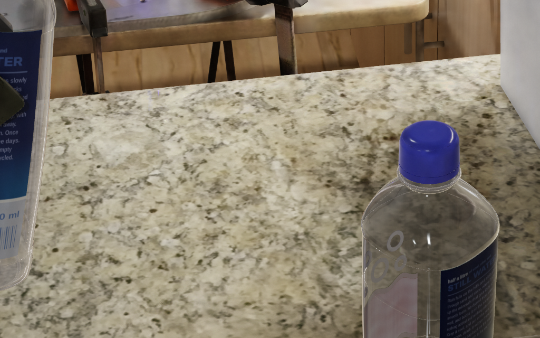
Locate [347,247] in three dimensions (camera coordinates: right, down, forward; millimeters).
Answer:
(51, 52, 880)

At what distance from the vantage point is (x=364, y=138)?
38.99 inches

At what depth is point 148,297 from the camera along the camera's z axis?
2.781 ft

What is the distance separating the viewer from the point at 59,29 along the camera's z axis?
3.706ft

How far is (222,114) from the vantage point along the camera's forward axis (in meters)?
1.030

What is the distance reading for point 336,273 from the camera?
33.77 inches

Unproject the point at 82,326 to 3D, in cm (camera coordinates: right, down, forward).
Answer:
(-11.7, 9.8, 82.8)

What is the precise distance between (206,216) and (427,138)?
0.972ft

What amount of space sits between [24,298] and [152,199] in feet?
0.423

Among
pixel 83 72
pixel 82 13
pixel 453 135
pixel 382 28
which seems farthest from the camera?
pixel 382 28

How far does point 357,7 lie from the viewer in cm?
115.4

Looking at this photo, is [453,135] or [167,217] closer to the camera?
[453,135]

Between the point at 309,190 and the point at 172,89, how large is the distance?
18.5cm

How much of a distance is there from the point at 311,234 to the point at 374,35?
1.513 metres

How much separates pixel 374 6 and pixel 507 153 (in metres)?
0.247

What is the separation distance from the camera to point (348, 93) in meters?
1.046

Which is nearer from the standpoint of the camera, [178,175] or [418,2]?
[178,175]

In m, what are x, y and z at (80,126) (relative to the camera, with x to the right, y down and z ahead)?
(-0.147, -0.033, 1.027)

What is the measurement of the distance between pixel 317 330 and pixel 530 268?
0.147 m

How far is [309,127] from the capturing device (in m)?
1.007

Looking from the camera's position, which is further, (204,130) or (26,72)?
(204,130)

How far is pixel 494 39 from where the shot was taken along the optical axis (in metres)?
1.402

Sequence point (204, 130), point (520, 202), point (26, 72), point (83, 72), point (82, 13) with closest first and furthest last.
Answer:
1. point (26, 72)
2. point (520, 202)
3. point (204, 130)
4. point (82, 13)
5. point (83, 72)
